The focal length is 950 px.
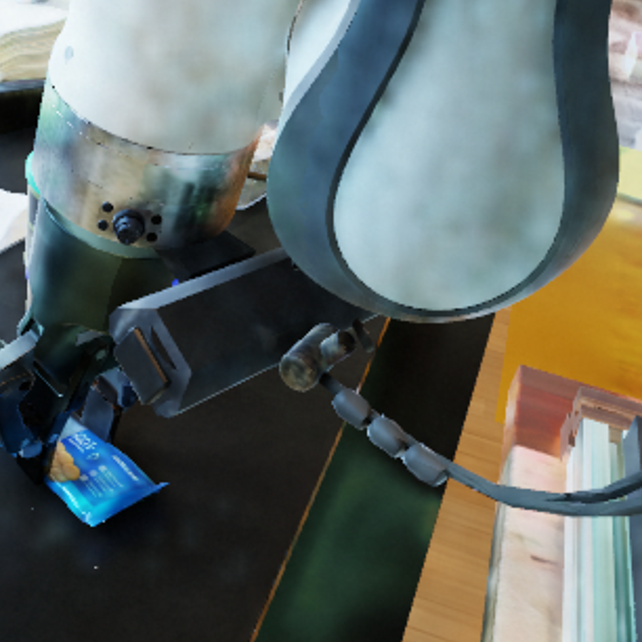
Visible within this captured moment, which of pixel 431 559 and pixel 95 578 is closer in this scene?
pixel 95 578

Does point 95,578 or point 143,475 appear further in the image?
point 143,475

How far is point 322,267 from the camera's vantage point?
0.283m

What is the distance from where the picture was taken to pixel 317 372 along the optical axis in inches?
14.22

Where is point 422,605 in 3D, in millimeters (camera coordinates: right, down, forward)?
(153, 431, 1461)

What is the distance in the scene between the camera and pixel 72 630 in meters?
0.425

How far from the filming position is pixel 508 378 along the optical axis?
2.029 meters

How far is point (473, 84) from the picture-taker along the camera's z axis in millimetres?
245

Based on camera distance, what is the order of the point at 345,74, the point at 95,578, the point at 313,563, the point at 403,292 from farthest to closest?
1. the point at 313,563
2. the point at 95,578
3. the point at 403,292
4. the point at 345,74

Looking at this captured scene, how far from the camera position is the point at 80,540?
1.540ft

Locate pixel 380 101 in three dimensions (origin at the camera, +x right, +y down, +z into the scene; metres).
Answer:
(0.015, -0.057, 0.250)

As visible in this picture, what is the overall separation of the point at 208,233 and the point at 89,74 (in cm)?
8.2

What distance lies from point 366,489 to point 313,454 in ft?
1.449

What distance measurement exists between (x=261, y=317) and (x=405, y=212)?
0.120 metres

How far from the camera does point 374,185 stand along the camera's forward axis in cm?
25.7

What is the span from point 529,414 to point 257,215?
0.919ft

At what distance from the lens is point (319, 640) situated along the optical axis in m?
0.819
